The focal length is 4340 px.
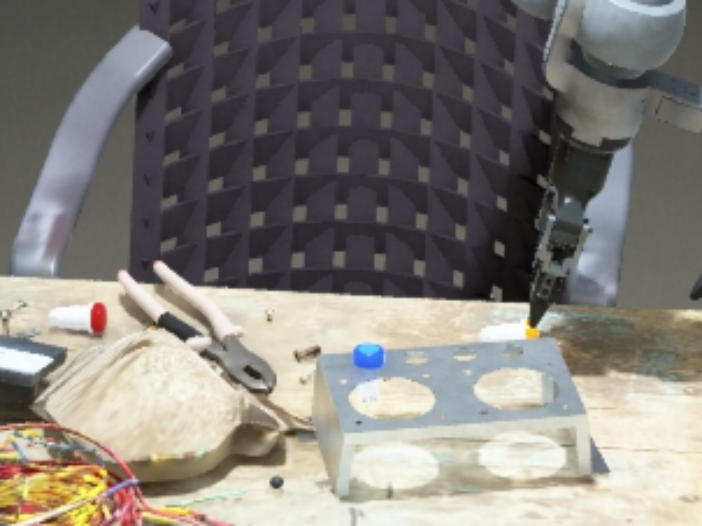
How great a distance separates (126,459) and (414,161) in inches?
37.70

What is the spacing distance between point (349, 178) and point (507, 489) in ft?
3.012

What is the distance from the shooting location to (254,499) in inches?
141.09

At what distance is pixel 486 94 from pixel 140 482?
3.049 ft

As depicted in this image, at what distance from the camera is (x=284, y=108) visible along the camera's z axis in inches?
175.16

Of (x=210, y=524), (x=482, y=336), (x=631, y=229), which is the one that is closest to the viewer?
(x=210, y=524)

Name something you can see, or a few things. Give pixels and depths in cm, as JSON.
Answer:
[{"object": "voltmeter", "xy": [8, 361], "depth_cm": 367.3}, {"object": "pink handled pliers", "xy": [231, 350], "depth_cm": 377.5}]

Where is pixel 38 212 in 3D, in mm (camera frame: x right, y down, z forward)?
(-297, -48, 4129)

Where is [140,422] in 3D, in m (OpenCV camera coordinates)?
(-0.174, 0.132, 3.599)

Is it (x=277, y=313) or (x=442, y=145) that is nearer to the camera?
(x=277, y=313)

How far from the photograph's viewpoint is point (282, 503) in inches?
140.85

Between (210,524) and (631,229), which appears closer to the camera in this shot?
(210,524)

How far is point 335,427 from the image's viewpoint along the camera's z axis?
358.9 centimetres

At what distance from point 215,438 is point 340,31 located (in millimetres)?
928

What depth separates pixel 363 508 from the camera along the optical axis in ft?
11.720

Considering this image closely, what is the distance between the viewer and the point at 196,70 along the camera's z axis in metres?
4.405

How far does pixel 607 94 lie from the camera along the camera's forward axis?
3645mm

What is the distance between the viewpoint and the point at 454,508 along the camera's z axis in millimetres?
3574
